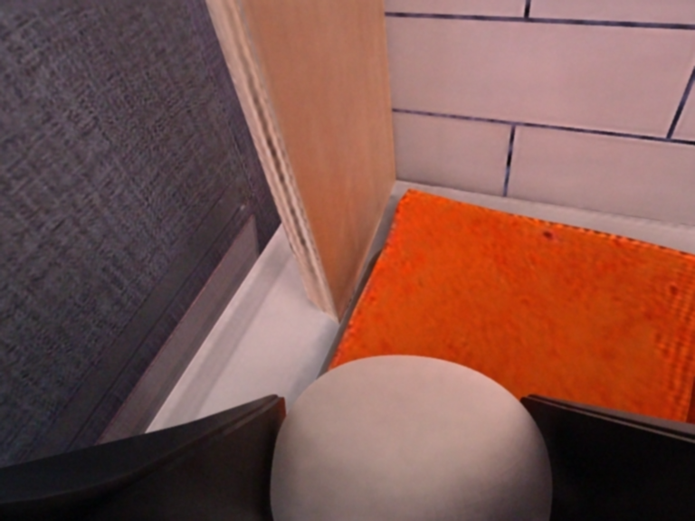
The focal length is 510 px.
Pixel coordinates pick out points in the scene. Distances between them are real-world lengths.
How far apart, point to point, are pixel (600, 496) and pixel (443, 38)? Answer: Roughly 14.8 cm
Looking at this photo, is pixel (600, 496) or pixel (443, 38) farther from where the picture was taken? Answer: Pixel (443, 38)
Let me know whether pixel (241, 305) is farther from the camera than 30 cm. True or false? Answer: False
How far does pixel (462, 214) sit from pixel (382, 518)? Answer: Roughly 14.4 cm
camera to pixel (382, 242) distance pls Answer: Roughly 20.6 cm
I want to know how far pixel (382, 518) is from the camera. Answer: Roughly 6.4 cm
